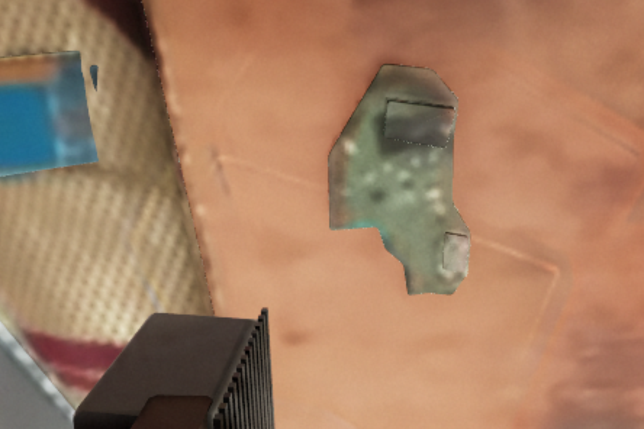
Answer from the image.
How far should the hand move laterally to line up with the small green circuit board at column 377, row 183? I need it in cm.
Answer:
1.5 centimeters to the left.
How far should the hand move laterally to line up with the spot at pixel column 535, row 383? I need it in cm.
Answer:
1.4 centimeters to the right.
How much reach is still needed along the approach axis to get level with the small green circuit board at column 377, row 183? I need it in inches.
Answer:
3.6 inches.
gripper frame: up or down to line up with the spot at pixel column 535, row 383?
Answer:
Down.
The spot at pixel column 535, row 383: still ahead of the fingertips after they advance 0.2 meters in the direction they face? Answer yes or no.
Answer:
No.
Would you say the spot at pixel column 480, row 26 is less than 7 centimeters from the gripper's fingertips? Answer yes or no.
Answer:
No.
